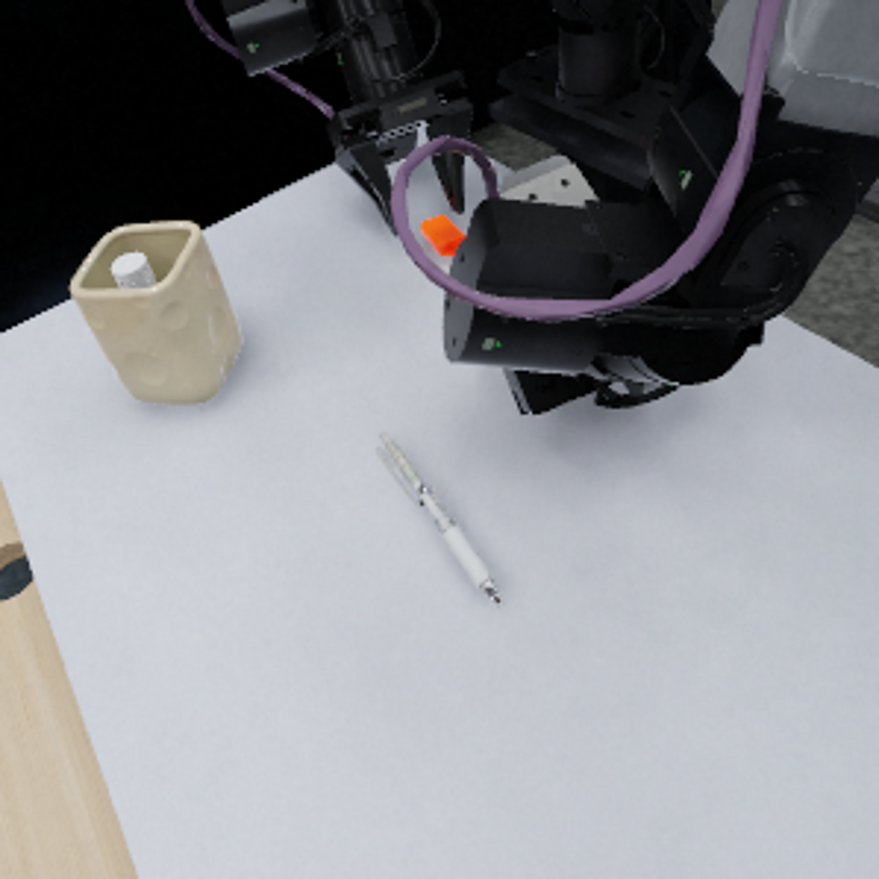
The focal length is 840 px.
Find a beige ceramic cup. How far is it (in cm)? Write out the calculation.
Position in the image: (183, 351)
Edge pixels: (118, 226), (206, 402)
Size in pixels = sqrt((206 - 118)^2 + (402 - 226)^2) = 197 px
True size ≈ 14.2 cm
Distance from the camera = focal length * true size / size in pixels = 840 * 14.2 / 197 = 60.5 cm
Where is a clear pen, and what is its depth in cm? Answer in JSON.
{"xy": [386, 454], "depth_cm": 53.4}
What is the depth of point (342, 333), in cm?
63.8
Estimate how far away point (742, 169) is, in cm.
27.8
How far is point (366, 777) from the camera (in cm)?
40.4
